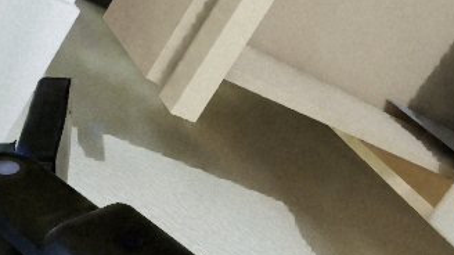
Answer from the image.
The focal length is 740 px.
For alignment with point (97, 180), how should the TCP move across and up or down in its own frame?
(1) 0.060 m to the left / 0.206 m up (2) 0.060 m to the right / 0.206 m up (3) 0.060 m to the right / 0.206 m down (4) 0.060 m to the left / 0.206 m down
(4)
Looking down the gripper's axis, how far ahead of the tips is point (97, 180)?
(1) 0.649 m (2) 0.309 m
(2)
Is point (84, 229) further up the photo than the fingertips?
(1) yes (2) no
(2)
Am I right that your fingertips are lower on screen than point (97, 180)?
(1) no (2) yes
(1)
